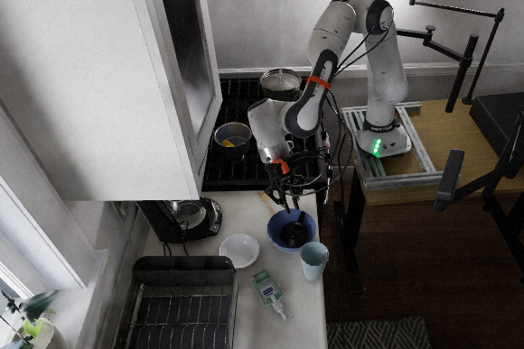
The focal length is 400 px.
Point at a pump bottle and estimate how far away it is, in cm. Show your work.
Location: (268, 289)
Edge pixels: (258, 272), (286, 321)
Apparent size = sqrt((286 - 258)^2 + (321 - 272)^2) = 56 px
Real size ≈ 17.7 cm
Depth = focal length * real size / apparent size = 400 * 17.7 / 56 = 126.4 cm
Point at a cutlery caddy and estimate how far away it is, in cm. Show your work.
Location: (218, 275)
Edge pixels: (133, 272), (232, 270)
Apparent size = sqrt((232 - 133)^2 + (272 - 270)^2) = 99 px
Real size ≈ 29.8 cm
Depth = focal length * real size / apparent size = 400 * 29.8 / 99 = 120.4 cm
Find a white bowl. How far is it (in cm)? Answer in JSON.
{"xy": [248, 251], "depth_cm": 141.1}
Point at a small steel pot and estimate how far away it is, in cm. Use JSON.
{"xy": [231, 134], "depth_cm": 176.1}
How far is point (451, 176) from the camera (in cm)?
96.1
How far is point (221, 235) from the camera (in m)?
1.463
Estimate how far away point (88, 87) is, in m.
0.740
